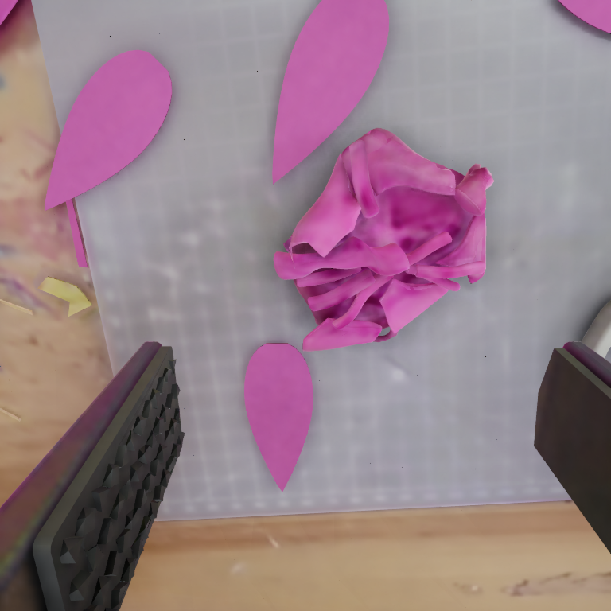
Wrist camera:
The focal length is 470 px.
Q1. Tell me the distance from the camera to the pink petal at x=284, y=402. A rough figure will do.
A1. 7 inches.

Q2. The yellow paper scrap at x=56, y=286 or the pink flower at x=371, y=234, which one's closer?
A2. The pink flower.

Q3. Need depth of the spot at pixel x=480, y=39 from the camera. A rough figure will do.
A3. 6 inches.

Q4. Please tell me the depth of the spot at pixel x=413, y=49 as seen from the camera. A rough figure will do.
A4. 6 inches.

Q5. How far into the scene is the spot at pixel x=398, y=151, counting from the camera? A rough figure will do.
A5. 5 inches.

